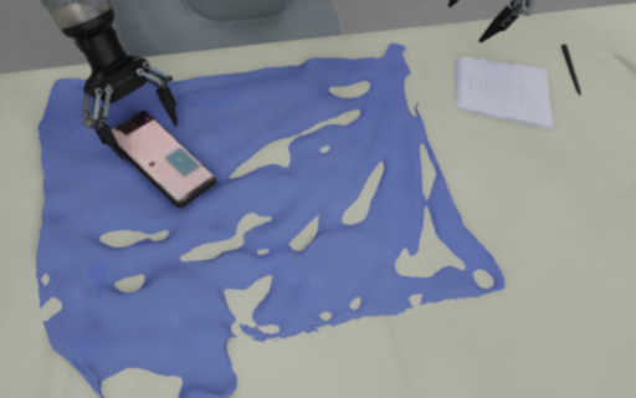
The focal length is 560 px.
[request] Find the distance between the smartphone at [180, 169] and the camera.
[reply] 815 millimeters.
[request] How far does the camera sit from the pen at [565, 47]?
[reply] 1190 millimeters.
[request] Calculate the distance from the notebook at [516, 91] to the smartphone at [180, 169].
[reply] 666 millimeters.
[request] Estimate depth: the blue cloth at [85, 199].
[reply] 770 millimeters.
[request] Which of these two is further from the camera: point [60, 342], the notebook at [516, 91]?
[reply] The notebook at [516, 91].
